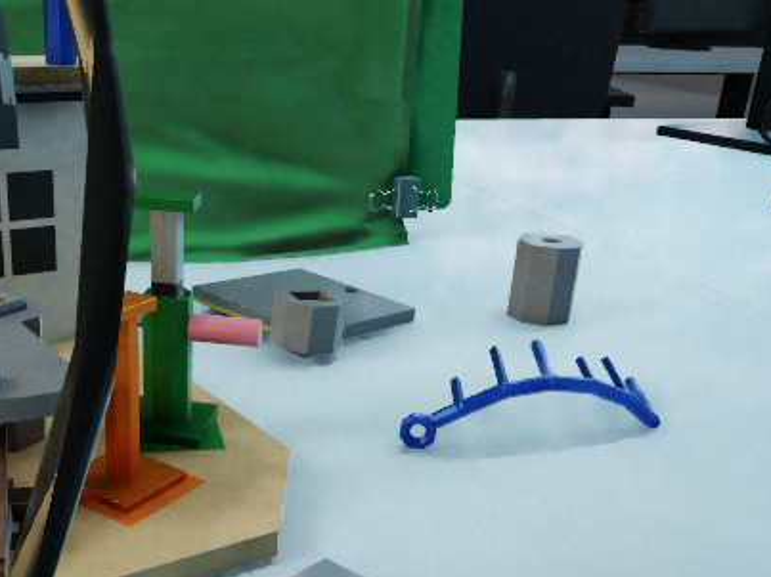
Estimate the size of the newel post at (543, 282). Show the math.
Real span ~ 5.9 cm
Edge pixels: (538, 324), (551, 233)
Span in the image = sqrt((551 - 538)**2 + (324 - 233)**2) = 92 px
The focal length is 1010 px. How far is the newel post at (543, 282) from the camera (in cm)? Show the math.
Distance from the camera = focal length * real span / span in the image = 1010 * 5.9 / 92 = 64.8 cm
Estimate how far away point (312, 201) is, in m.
0.782
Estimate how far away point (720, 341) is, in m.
0.617
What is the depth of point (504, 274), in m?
0.738
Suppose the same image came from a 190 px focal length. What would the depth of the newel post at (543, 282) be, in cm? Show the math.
Distance from the camera = focal length * real span / span in the image = 190 * 5.9 / 92 = 12.2 cm
